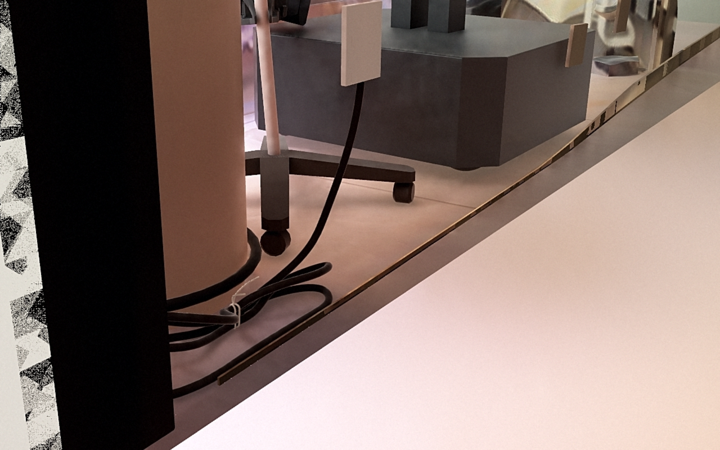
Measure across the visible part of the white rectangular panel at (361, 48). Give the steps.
Physical size: about 9.7 cm
Endpoints: (361, 82), (362, 2)
Size in the image = sqrt((362 - 361)^2 + (82 - 2)^2) = 80 px
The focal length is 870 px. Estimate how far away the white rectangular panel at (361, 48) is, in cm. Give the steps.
Depth = focal length * physical size / size in the image = 870 * 9.7 / 80 = 105.5 cm
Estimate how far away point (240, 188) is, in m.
1.153
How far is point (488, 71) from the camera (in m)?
1.592
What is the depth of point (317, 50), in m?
1.745
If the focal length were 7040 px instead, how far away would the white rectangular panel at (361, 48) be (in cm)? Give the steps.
Depth = focal length * physical size / size in the image = 7040 * 9.7 / 80 = 853.6 cm
